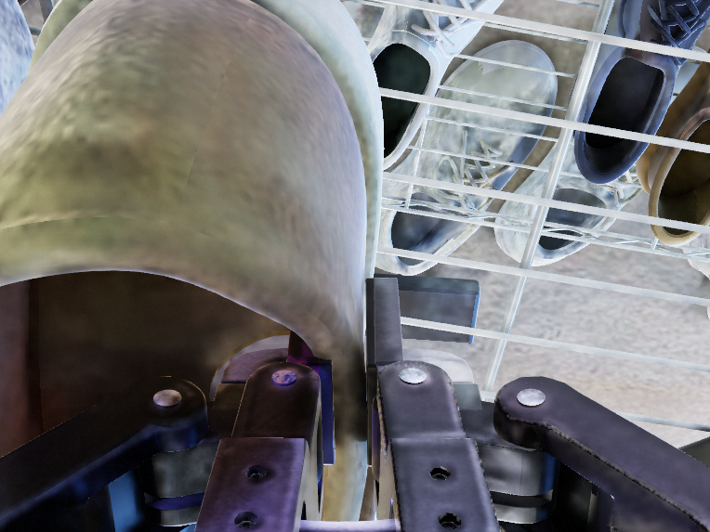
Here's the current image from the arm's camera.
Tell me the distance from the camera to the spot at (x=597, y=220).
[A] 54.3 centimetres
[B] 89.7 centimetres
B
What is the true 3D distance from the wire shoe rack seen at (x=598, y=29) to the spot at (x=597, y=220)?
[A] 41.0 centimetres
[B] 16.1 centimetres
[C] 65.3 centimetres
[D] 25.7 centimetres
C
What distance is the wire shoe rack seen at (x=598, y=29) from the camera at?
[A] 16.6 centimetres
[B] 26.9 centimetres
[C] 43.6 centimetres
B
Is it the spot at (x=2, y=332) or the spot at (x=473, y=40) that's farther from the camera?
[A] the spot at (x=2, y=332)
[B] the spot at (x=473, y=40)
B
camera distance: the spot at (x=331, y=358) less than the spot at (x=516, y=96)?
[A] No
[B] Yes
B
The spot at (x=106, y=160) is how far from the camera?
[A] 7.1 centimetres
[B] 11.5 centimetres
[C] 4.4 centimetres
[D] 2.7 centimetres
B
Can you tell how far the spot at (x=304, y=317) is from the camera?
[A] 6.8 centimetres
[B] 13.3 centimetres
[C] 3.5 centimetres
B
